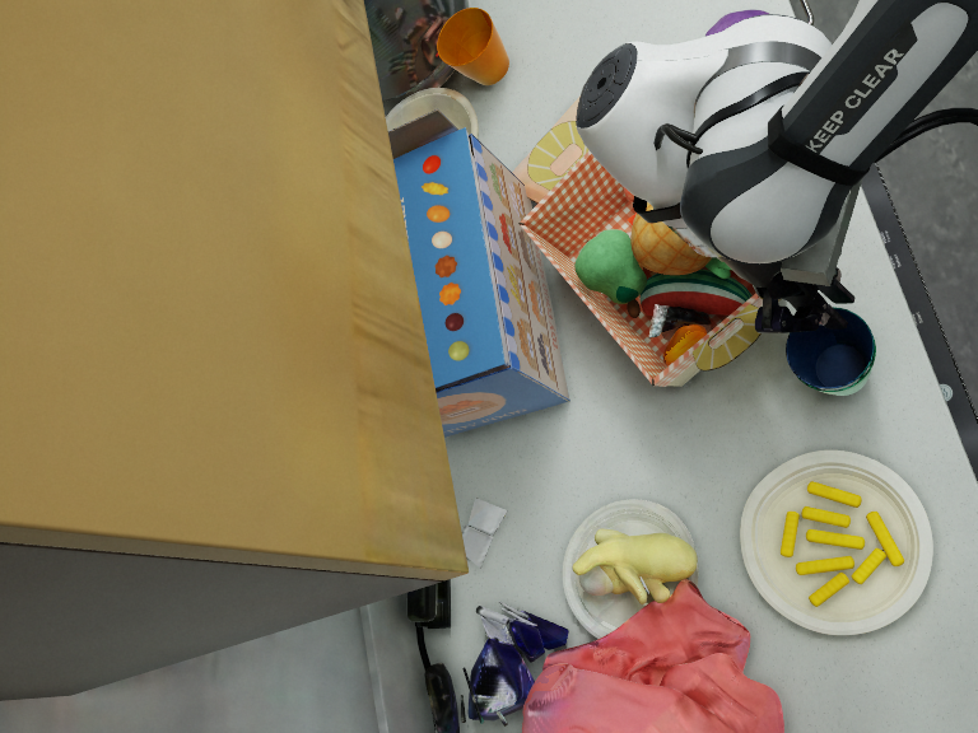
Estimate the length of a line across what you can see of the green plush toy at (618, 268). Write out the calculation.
Real size ≈ 7.8 cm
Edge pixels: (584, 245), (645, 286)
Size in the image = √((645 - 584)² + (286 - 245)²) = 73 px
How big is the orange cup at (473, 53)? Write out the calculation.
Real size ≈ 9.5 cm
Edge pixels: (454, 15), (489, 84)
Size in the image = √((489 - 454)² + (84 - 15)²) = 77 px
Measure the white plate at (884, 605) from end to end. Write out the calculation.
Real size ≈ 17.7 cm
Edge pixels: (740, 542), (933, 542)
Size in the image = 933 - 740 = 193 px
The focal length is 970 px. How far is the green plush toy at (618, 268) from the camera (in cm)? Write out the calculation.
Depth = focal length × real size / size in the image = 970 × 7.8 / 73 = 103.6 cm
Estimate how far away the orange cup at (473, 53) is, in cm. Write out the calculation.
Depth = focal length × real size / size in the image = 970 × 9.5 / 77 = 119.7 cm
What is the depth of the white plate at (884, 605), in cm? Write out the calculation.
Depth = focal length × real size / size in the image = 970 × 17.7 / 193 = 89.0 cm
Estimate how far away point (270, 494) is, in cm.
42.9
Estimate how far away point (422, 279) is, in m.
1.030
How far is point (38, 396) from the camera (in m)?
0.332
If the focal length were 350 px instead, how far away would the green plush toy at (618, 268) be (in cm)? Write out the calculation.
Depth = focal length × real size / size in the image = 350 × 7.8 / 73 = 37.4 cm
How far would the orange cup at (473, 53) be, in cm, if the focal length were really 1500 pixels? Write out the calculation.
Depth = focal length × real size / size in the image = 1500 × 9.5 / 77 = 185.1 cm
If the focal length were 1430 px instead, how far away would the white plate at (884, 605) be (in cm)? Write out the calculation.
Depth = focal length × real size / size in the image = 1430 × 17.7 / 193 = 131.1 cm
